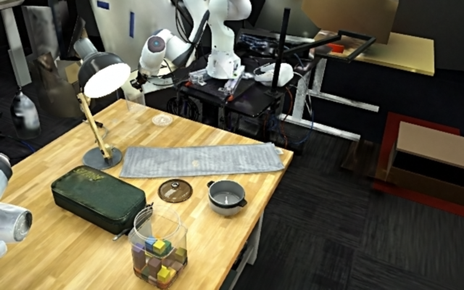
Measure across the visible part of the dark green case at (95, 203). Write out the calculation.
Actual size ≈ 16.9 cm
Edges: (85, 220), (113, 176)
Apparent size = sqrt((113 - 85)^2 + (220 - 176)^2) = 52 px
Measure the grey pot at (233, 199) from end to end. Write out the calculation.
Actual size ≈ 12.9 cm
Edges: (208, 199), (244, 195)
Apparent size = sqrt((244 - 208)^2 + (199 - 195)^2) = 36 px
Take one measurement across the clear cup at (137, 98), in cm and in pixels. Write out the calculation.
Actual size ≈ 8.2 cm
Edges: (126, 102), (144, 97)
Apparent size = sqrt((144 - 126)^2 + (102 - 97)^2) = 19 px
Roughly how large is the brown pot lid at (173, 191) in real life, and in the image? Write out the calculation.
Actual size ≈ 12.4 cm
Edges: (157, 191), (192, 191)
Apparent size = 192 - 157 = 35 px
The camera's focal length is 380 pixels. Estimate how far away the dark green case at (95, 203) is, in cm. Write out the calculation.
Depth = focal length * actual size / apparent size = 380 * 16.9 / 52 = 123.5 cm
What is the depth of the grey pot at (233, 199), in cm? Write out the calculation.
Depth = focal length * actual size / apparent size = 380 * 12.9 / 36 = 136.2 cm
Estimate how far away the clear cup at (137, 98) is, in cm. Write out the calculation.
Depth = focal length * actual size / apparent size = 380 * 8.2 / 19 = 164.0 cm
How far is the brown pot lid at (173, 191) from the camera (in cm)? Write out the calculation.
Depth = focal length * actual size / apparent size = 380 * 12.4 / 35 = 134.6 cm
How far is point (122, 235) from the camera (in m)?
1.175
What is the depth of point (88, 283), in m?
1.029
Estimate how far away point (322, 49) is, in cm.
257.7
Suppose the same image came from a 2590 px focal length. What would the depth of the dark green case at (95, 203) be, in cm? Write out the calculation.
Depth = focal length * actual size / apparent size = 2590 * 16.9 / 52 = 841.7 cm
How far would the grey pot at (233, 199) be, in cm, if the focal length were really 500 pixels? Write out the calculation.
Depth = focal length * actual size / apparent size = 500 * 12.9 / 36 = 179.2 cm
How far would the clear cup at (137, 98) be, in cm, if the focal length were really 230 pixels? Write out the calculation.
Depth = focal length * actual size / apparent size = 230 * 8.2 / 19 = 99.3 cm
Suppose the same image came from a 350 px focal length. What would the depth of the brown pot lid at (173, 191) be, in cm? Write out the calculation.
Depth = focal length * actual size / apparent size = 350 * 12.4 / 35 = 124.0 cm
